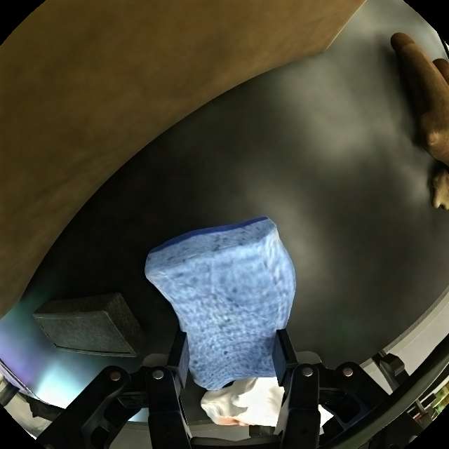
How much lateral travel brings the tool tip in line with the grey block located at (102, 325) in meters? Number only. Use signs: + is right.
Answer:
-0.101
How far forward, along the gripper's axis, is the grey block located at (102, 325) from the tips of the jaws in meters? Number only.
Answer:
0.007
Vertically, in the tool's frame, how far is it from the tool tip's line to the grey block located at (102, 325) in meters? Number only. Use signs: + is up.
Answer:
-0.019
